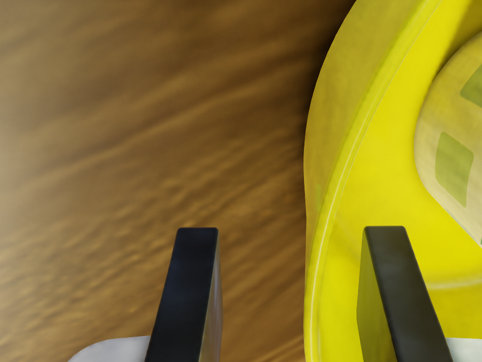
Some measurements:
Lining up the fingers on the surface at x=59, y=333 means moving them 6 centimeters left and 5 centimeters down.
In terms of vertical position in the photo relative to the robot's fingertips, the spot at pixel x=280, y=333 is further down.
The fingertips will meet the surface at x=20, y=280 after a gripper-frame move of 7 centimeters left, 3 centimeters down and 3 centimeters forward.
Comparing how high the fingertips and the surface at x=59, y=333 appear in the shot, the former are higher.
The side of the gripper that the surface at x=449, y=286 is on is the right.
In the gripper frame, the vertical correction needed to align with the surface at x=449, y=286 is 6 centimeters down.
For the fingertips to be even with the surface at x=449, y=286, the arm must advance 7 centimeters.
